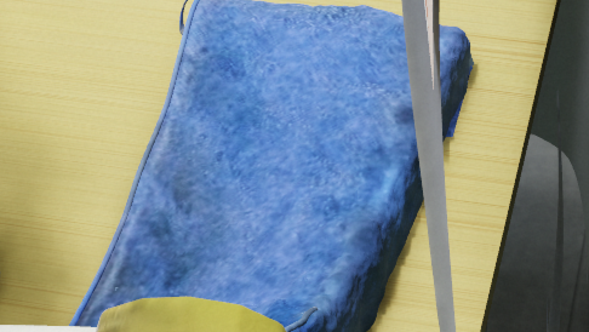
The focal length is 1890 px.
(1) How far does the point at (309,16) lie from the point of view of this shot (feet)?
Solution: approximately 4.1 feet
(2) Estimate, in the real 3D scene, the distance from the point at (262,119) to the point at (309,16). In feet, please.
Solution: approximately 0.3 feet
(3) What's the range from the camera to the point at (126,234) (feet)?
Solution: approximately 3.8 feet
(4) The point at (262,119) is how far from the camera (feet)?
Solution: approximately 3.9 feet
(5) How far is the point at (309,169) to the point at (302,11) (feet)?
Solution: approximately 0.5 feet
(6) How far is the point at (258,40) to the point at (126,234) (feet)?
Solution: approximately 0.6 feet
